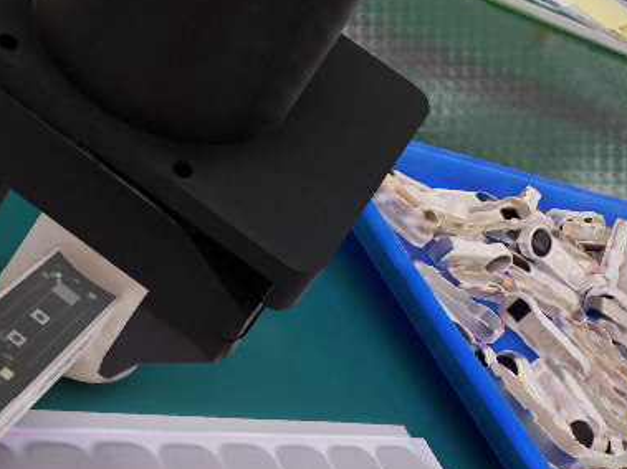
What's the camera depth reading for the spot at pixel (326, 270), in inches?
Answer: 22.3in, roughly.
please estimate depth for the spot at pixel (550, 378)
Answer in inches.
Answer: 22.7in.
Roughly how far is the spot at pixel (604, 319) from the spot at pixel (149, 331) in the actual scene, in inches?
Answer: They're about 18.8in apart.
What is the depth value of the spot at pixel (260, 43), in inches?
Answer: It's roughly 7.9in from the lens.
